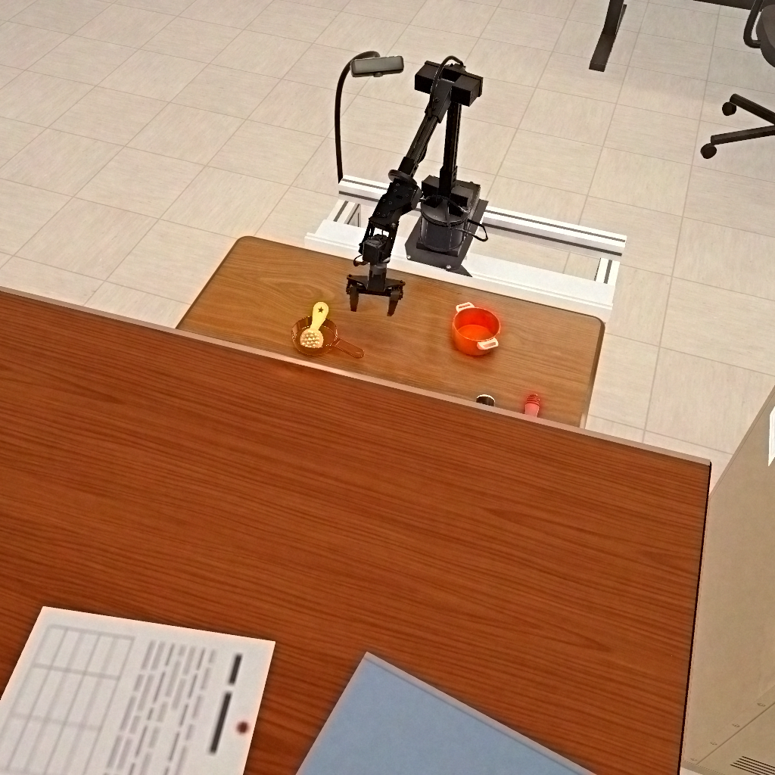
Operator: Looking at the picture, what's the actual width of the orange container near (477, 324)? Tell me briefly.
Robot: Measured across, the orange container near (477, 324) comes to 0.08 m.
